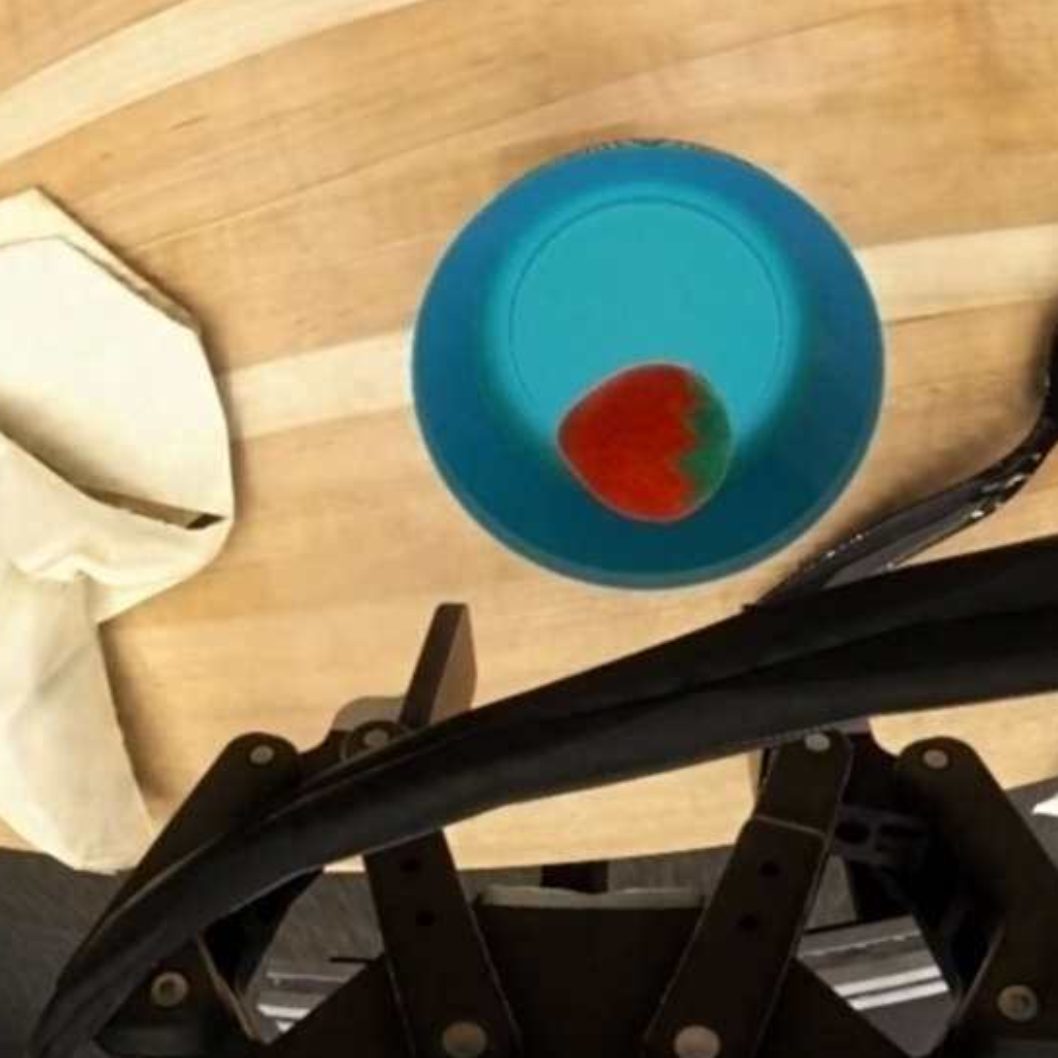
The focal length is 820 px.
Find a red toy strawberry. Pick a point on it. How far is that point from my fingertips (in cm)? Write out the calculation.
Where the fingertips would meet: at (605, 632), depth ≈ 17.2 cm
Red toy strawberry: at (633, 437), depth ≈ 21.1 cm
Ahead = object depth - fingertip depth = 21.1 - 17.2 = 3.9 cm
Right of the fingertips ≈ 0.6 cm
Down from the fingertips ≈ -4.2 cm
Straight-line distance = √(ahead² + right² + down²) = √(3.9² + 0.6² + (-4.2)²) = 5.8 cm
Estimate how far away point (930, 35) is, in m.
0.226
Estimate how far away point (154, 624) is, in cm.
32.7
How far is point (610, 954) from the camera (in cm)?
9.1
